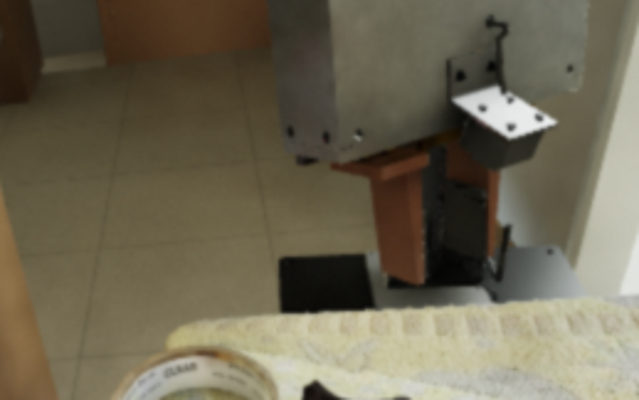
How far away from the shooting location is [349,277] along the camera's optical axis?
4.218 feet

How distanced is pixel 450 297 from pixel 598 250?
58.3 cm

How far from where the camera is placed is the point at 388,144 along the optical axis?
33.7cm

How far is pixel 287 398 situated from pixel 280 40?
8.02 inches

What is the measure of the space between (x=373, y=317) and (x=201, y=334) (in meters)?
0.114

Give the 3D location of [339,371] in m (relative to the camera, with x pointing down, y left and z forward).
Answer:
(0.104, -0.011, 0.446)

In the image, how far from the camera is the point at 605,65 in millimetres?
1537

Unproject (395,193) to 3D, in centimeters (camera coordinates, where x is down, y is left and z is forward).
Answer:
(-0.1, -3.4, 36.9)

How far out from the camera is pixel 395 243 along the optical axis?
0.381 metres

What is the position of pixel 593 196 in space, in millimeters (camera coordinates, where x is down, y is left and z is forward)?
(8, -515, 1609)

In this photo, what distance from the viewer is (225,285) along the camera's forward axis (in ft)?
6.330

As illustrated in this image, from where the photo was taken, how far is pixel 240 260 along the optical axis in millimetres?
2035

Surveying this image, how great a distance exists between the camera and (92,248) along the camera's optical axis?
6.882 feet

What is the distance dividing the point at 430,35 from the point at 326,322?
21.4cm

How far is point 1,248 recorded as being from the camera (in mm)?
1050

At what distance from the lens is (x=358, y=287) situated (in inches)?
49.60
